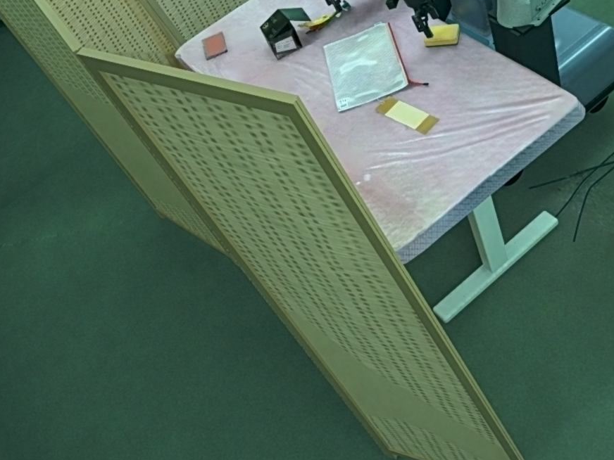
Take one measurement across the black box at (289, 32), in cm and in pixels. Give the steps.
Actual size ≈ 15.4 cm
Endpoints: (277, 9), (298, 49)
Size in pixels = √((298 - 277)² + (49 - 9)²) = 45 px
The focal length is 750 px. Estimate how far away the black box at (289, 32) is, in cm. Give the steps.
Depth = focal length × actual size / size in pixels = 750 × 15.4 / 45 = 256.7 cm
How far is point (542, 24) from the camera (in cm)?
240.3
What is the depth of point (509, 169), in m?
2.068
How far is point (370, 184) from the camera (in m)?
2.120
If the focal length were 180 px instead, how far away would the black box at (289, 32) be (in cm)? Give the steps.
Depth = focal length × actual size / size in pixels = 180 × 15.4 / 45 = 61.6 cm
